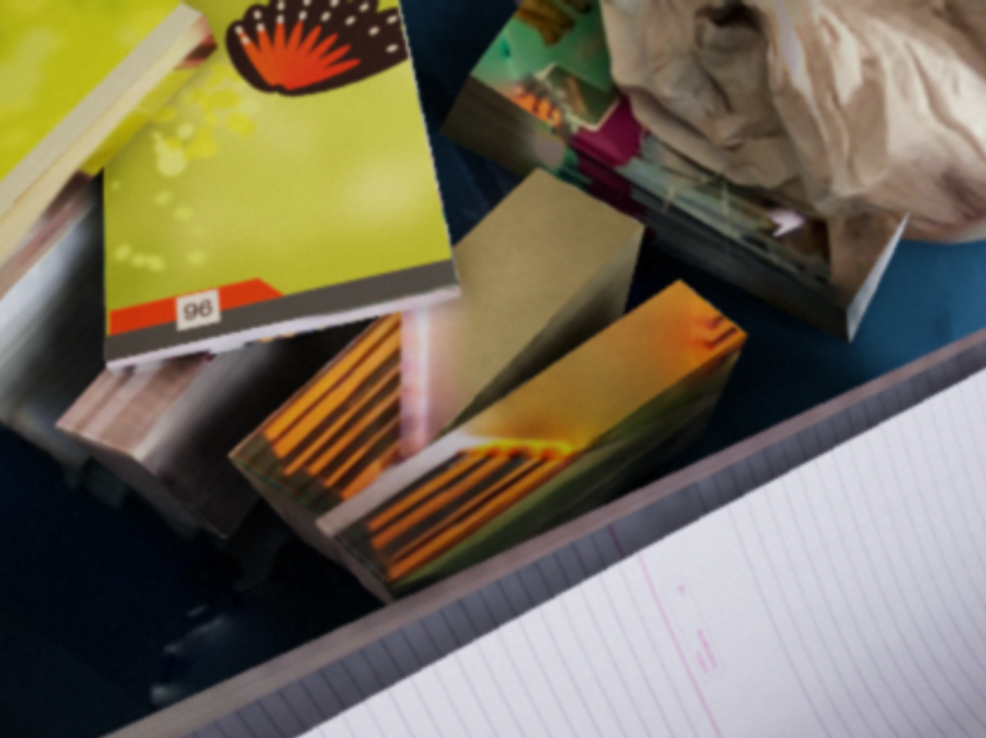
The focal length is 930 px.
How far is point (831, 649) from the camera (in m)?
0.361
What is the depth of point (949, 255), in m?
0.690
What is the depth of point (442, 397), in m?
0.461
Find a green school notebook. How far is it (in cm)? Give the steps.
Location: (314, 189)
Endpoints: (103, 197), (426, 129)
Span in pixels = sqrt((426 - 103)**2 + (197 - 129)**2) = 330 px
Physical span ~ 16.7 cm
Depth = focal length * physical span / span in pixels = 930 * 16.7 / 330 = 47.1 cm
